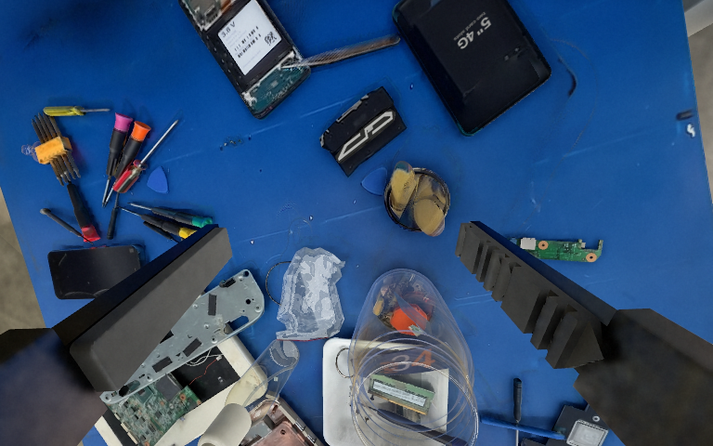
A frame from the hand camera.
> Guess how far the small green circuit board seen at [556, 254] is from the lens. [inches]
It's roughly 8.6 in from the lens.
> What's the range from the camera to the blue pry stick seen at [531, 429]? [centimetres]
It's 23.0 cm away.
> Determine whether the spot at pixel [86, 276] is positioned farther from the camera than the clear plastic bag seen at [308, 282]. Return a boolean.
True
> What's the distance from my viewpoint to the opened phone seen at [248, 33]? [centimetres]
Approximately 24.8 cm.
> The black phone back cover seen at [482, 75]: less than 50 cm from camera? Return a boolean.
True
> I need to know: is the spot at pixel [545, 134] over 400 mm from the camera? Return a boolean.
False
